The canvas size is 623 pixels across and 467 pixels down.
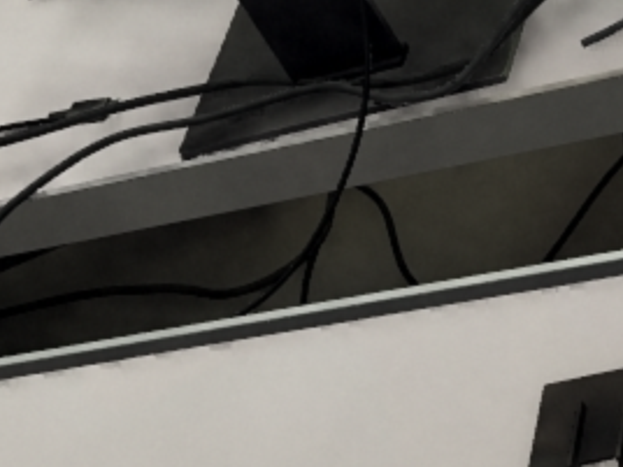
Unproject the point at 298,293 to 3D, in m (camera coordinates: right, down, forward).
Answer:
(-0.013, 0.059, 3.298)

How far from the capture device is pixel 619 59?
6.443 feet

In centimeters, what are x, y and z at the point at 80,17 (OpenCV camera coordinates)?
(-16.0, -14.9, 231.7)

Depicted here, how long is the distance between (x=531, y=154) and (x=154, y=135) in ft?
3.887

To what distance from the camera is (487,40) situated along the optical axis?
2005 mm

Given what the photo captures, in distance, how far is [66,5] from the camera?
2.340 meters

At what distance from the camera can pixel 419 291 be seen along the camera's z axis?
186.4cm

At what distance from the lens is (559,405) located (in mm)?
1744

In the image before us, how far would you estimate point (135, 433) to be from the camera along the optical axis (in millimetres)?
1910

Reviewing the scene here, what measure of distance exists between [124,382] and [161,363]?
0.025m

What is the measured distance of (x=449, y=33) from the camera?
2060mm

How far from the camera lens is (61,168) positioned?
2.131 metres

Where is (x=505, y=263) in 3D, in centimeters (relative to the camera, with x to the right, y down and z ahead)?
(18.3, 2.8, 317.4)

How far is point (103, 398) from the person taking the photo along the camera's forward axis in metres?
1.953
